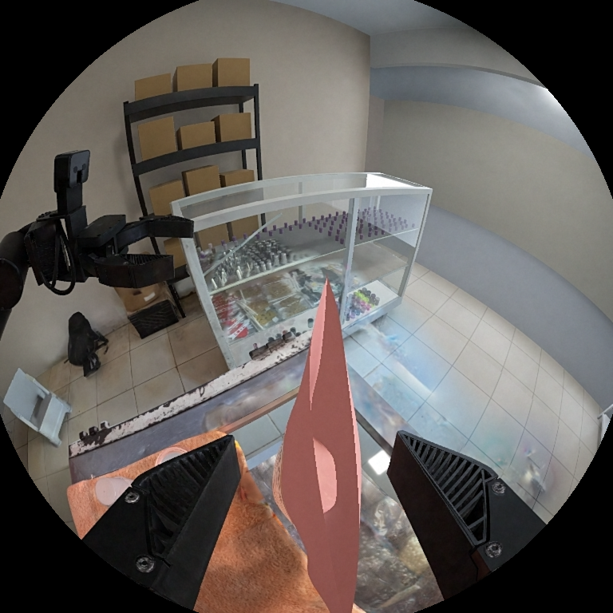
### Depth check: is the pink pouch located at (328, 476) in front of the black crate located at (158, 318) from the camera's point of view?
yes

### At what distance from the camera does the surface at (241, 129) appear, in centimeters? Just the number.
120.7

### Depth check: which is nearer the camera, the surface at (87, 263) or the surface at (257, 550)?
surface at (257, 550)

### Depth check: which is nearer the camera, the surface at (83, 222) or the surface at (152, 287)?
surface at (83, 222)

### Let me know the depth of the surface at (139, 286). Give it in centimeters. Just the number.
17.9

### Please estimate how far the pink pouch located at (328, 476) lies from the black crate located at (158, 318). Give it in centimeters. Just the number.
192.5

